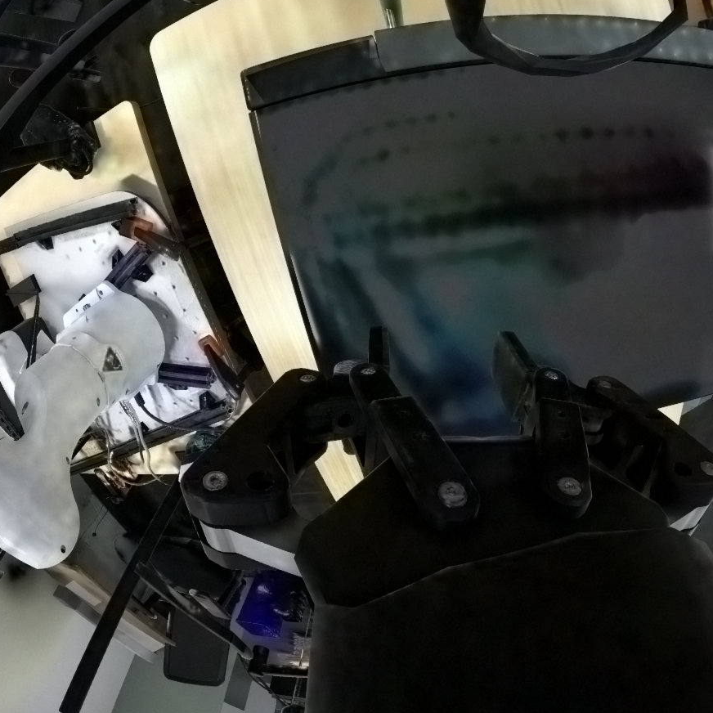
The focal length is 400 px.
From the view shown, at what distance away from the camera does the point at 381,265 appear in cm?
24.1

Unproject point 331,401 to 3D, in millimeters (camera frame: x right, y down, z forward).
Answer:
(-7, 14, 120)

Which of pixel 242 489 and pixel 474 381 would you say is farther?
pixel 474 381

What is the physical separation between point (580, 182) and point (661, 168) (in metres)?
0.062

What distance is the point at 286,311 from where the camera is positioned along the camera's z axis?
559 mm

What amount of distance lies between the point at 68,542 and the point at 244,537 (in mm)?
398

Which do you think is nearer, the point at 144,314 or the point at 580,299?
the point at 580,299

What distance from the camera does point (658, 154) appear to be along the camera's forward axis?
176 mm

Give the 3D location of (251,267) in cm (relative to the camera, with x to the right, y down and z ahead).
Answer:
(-14.5, -12.0, 53.1)

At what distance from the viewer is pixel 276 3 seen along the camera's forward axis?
1.122 feet

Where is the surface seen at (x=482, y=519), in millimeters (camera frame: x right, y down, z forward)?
(25, 33, 74)

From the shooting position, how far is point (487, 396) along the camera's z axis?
0.924ft

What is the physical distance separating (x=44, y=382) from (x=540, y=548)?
1.677 feet

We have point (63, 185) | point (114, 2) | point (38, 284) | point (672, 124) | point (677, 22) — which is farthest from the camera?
point (38, 284)

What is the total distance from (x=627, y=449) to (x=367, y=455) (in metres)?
0.080

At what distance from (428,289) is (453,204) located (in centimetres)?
5.6

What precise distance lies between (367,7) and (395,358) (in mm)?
403

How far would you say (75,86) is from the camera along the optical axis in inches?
43.64

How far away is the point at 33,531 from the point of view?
28.3 centimetres

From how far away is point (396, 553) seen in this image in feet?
0.222

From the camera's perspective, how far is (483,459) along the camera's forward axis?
9.1cm

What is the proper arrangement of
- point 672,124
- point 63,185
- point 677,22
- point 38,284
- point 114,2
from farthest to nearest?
point 38,284 > point 63,185 > point 672,124 > point 677,22 > point 114,2

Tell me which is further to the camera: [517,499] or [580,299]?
[580,299]
